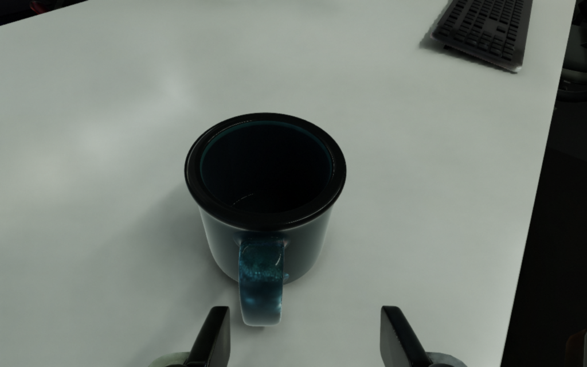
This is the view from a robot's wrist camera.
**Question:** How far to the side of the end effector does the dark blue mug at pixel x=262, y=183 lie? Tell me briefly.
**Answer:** Approximately 32 mm left.

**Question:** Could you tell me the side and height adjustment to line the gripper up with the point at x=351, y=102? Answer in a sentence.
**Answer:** Move 70 mm right and 125 mm up to align with the point at x=351, y=102.

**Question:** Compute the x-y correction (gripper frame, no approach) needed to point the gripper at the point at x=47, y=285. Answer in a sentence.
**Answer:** The alignment correction needed for the point at x=47, y=285 in the tool frame is 186 mm left and 30 mm down.

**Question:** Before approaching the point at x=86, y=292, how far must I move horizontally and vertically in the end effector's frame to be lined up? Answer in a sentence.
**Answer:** To center the point at x=86, y=292 on the tool axis, the gripper moves 156 mm left and 34 mm down.

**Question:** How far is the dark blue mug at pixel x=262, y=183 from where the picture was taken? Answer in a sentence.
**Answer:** That's 286 mm.

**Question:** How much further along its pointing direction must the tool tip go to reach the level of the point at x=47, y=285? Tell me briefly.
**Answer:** About 98 mm, forward only.

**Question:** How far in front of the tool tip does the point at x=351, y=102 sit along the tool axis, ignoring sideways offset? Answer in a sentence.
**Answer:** That'd be 302 mm.

